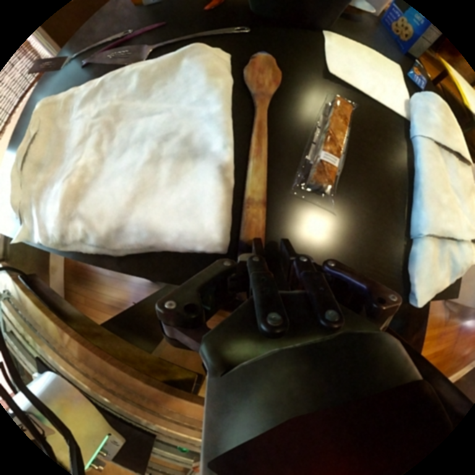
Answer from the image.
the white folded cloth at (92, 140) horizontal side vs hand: left
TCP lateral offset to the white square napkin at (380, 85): 19.2cm right
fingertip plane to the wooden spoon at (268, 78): 8.4cm
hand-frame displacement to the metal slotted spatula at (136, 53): 18.8cm left, 27.0cm up, 12.5cm forward
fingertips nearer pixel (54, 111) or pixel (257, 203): pixel (257, 203)
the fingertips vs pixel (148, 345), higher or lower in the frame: higher
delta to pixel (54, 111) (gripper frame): 31.1cm left, 18.9cm up, 6.8cm forward
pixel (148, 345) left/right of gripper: left
